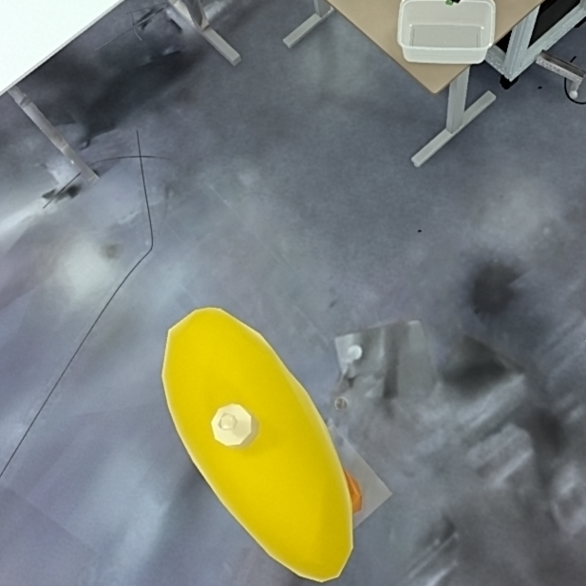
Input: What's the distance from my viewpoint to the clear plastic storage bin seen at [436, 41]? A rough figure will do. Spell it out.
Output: Two hundred seventy-seven centimetres.
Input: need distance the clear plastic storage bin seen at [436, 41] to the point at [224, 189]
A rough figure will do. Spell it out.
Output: One hundred thirty-one centimetres.
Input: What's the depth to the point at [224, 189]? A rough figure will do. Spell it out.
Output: Three hundred seventy centimetres.
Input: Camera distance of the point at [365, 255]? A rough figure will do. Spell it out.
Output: Three hundred fifty-one centimetres.
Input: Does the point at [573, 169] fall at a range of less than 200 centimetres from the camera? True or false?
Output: False.
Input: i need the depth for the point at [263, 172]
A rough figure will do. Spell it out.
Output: Three hundred sixty-nine centimetres.
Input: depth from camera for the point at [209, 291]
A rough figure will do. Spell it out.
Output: Three hundred fifty-six centimetres.
